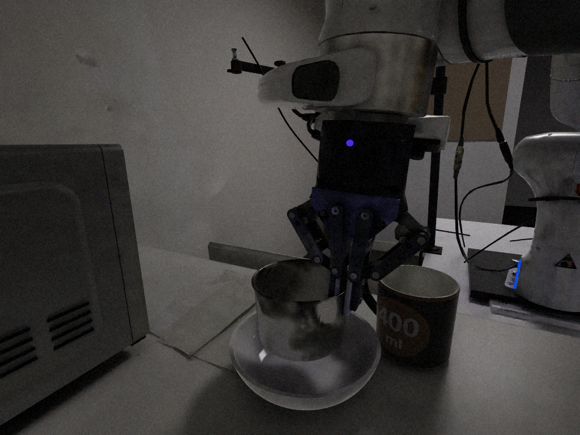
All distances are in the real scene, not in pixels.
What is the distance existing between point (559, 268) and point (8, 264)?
939 mm

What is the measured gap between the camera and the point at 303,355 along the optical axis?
0.277m

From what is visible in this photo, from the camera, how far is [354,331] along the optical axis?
359 mm

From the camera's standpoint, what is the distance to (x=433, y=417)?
0.283 metres

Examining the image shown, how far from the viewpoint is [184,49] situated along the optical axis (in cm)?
156.1

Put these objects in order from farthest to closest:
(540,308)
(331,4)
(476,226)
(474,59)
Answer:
1. (476,226)
2. (540,308)
3. (474,59)
4. (331,4)

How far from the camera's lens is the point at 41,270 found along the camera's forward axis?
0.894 feet

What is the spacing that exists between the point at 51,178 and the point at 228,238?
1777 mm

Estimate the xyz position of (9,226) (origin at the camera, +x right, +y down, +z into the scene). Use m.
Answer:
(-0.233, 0.008, 0.250)

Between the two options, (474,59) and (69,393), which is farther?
(69,393)

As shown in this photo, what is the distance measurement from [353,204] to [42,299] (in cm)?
29.3

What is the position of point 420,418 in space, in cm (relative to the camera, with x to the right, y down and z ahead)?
(12.2, 18.8, 28.2)

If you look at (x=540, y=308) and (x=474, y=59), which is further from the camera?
(x=540, y=308)

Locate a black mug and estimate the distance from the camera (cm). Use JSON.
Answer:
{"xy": [422, 322], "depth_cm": 32.6}

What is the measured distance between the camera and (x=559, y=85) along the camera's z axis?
1.871 feet

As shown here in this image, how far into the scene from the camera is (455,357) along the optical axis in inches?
14.21

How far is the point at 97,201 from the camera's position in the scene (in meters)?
0.312

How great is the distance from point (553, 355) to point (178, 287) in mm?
556
